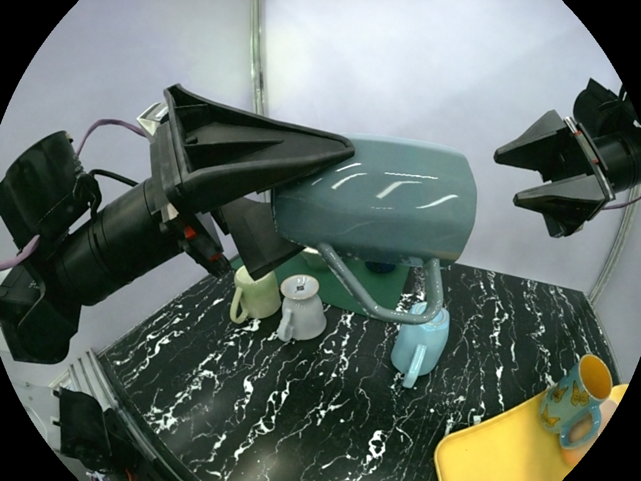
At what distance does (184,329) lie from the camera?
1.373ft

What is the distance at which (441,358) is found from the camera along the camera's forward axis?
34.3 centimetres

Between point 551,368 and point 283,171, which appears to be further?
point 551,368

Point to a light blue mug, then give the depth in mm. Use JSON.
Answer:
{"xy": [422, 349], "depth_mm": 283}

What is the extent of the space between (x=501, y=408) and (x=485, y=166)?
0.54 metres

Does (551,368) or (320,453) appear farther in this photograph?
(551,368)

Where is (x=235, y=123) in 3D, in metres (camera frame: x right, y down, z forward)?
(-0.046, -0.064, 0.110)

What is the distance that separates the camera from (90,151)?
0.29 meters

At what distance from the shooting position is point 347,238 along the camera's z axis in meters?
0.12

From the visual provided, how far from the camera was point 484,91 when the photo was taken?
39.4 centimetres

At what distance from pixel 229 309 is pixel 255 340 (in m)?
0.11

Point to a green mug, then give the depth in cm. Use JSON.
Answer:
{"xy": [256, 303], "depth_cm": 43.6}

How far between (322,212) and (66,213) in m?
0.16

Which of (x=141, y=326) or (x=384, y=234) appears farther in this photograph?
(x=141, y=326)

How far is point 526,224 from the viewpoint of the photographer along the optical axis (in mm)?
476

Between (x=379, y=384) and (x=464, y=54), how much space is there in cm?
73.5

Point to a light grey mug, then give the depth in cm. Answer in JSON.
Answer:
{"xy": [298, 317], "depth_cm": 38.9}

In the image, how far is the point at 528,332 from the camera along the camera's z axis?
1.120ft

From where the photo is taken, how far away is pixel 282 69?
59.9 cm

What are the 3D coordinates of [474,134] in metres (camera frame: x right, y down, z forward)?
(0.387, -0.266, 0.458)
